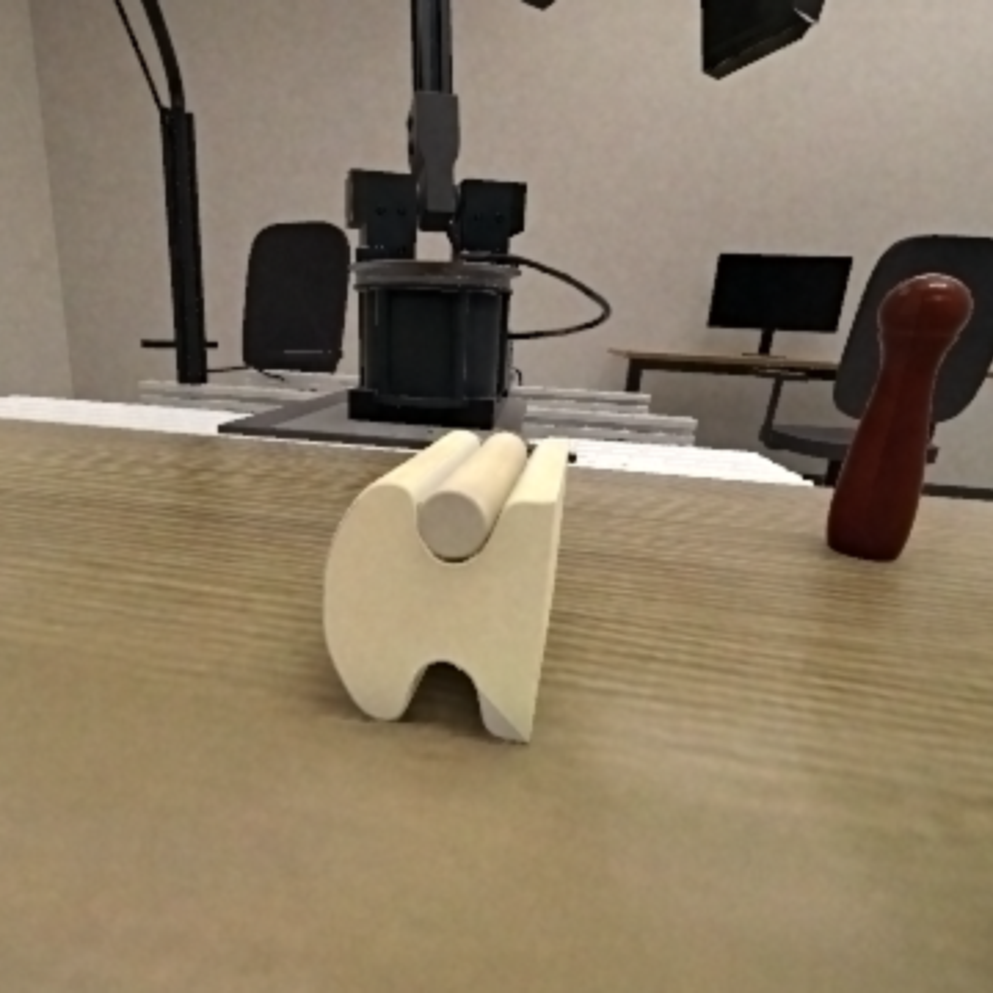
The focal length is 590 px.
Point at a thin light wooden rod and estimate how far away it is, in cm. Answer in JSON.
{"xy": [475, 481], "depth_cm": 7.7}
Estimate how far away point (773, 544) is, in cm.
16.6
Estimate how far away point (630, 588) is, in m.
0.13
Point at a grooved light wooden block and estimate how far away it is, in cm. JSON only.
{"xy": [368, 564], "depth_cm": 7.8}
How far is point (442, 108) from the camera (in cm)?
32.9
